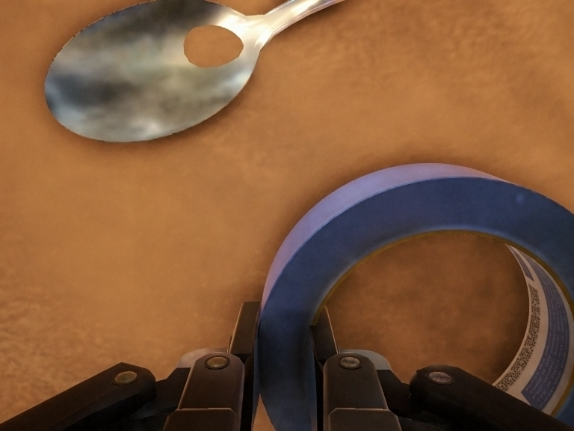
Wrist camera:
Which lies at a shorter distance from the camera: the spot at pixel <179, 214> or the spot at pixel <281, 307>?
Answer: spot at pixel <281, 307>
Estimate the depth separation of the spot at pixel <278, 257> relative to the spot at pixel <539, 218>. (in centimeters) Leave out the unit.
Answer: 2.1
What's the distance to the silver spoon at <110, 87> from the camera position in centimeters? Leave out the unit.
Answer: 13.5
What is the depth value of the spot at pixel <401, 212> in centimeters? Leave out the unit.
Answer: 11.5
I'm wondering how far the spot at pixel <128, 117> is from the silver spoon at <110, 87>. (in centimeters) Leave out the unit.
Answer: 1.1
